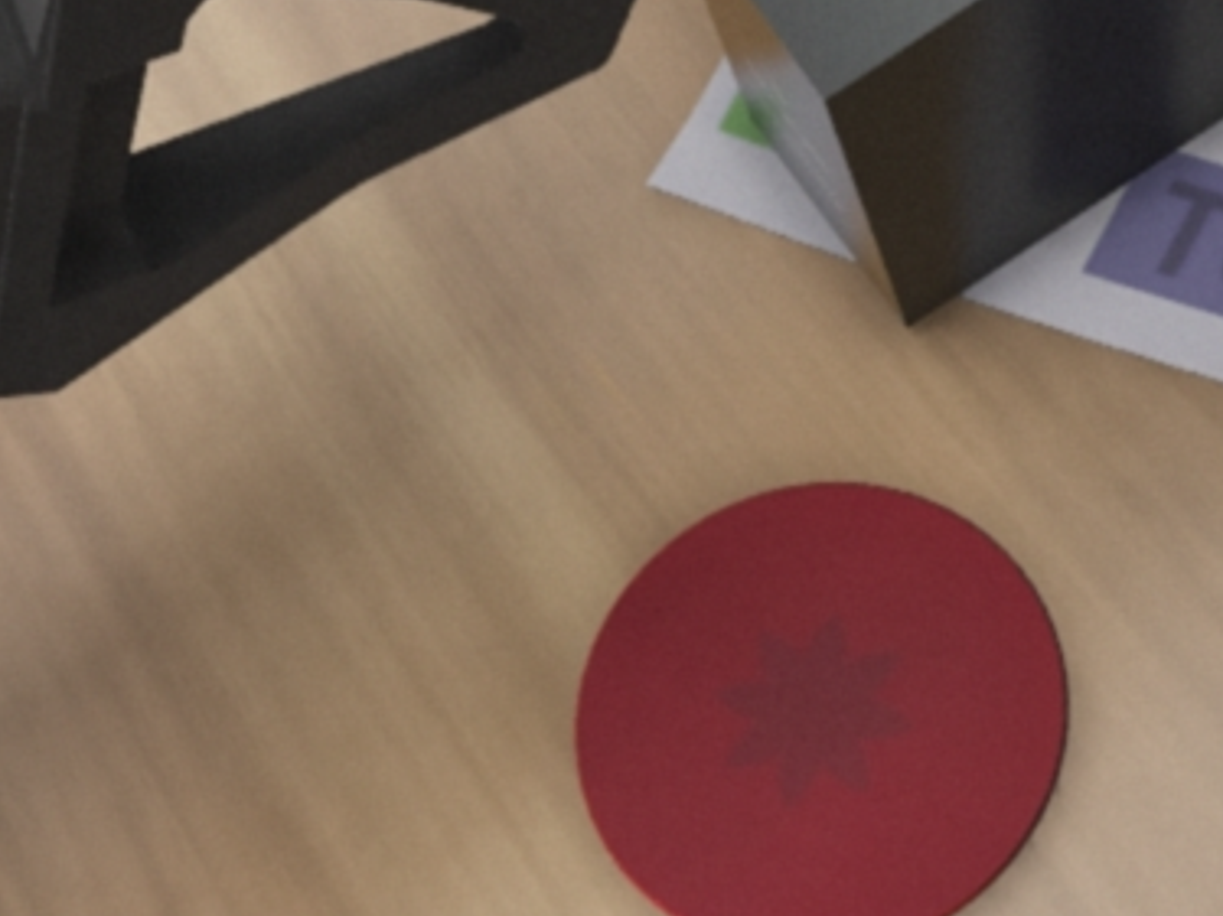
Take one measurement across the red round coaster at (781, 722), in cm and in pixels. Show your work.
Actual size ≈ 9.1 cm
Edge pixels: (573, 720), (1068, 720)
Size in the image = 1068 − 573 = 495 px
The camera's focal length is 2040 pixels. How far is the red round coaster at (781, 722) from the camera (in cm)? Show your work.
Distance = focal length × actual size / size in the image = 2040 × 9.1 / 495 = 37.5 cm
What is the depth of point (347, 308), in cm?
43.3
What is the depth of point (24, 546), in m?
0.437
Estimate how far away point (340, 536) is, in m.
0.415
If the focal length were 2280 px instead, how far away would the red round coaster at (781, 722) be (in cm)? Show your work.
Distance = focal length × actual size / size in the image = 2280 × 9.1 / 495 = 41.9 cm
